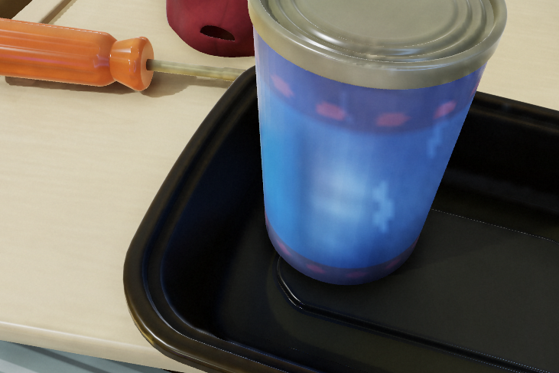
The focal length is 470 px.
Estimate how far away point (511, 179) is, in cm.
23.6
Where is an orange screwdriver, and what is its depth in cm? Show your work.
Position in the image: (89, 57)
Endpoints: (101, 86), (108, 33)
Apparent span = sqrt((108 - 101)^2 + (86 - 33)^2) = 53 px
Real span ≈ 2.9 cm
Depth = focal length * real span / apparent span = 470 * 2.9 / 53 = 25.7 cm
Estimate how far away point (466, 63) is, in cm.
11.7
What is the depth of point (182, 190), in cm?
17.5
